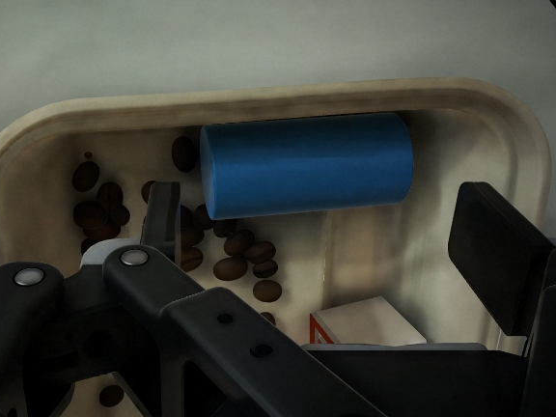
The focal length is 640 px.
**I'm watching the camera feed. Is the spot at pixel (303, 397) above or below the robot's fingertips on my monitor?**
In the image, the spot at pixel (303, 397) is below the robot's fingertips.

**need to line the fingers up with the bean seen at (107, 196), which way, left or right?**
Horizontally, the bean seen at (107, 196) is offset from the gripper to the left.

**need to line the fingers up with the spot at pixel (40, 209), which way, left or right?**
Horizontally, the spot at pixel (40, 209) is offset from the gripper to the left.

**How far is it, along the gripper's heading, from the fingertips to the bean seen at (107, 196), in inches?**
Counting only the direction the gripper points, the bean seen at (107, 196) is ahead of the jaw tips by 1.1 in.

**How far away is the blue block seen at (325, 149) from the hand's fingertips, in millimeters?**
From the fingertips, the distance to the blue block seen at (325, 149) comes to 20 mm.

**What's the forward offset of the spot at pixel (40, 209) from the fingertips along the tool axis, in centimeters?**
The approach-axis offset between the TCP and the spot at pixel (40, 209) is 1.0 cm.

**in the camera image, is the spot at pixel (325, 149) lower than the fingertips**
No.

